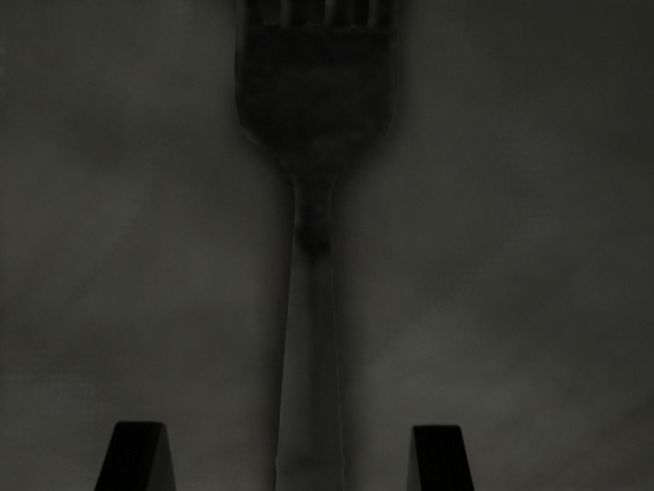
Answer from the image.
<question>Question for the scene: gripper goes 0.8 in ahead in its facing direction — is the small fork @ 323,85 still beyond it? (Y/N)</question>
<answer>Y</answer>
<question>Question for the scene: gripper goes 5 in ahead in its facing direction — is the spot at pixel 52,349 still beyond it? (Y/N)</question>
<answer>N</answer>
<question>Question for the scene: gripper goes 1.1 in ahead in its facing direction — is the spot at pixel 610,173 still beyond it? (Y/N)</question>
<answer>Y</answer>
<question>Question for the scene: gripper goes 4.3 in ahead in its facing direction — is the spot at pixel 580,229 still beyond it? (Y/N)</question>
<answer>N</answer>
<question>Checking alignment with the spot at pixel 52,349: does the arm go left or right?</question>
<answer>From what I can see, left.</answer>
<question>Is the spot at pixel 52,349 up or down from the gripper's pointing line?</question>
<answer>Move the gripper down.</answer>
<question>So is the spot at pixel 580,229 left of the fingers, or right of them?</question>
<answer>Confirmed: right.</answer>
